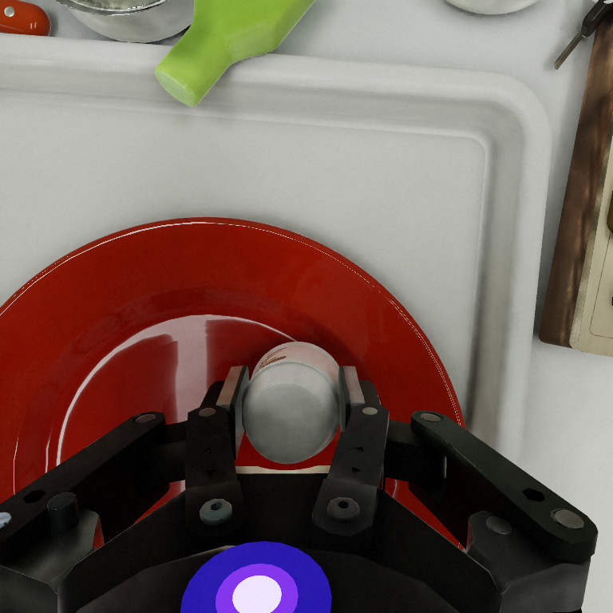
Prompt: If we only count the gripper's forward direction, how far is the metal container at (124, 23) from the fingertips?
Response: 67 mm.

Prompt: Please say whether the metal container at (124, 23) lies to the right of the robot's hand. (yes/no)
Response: No.

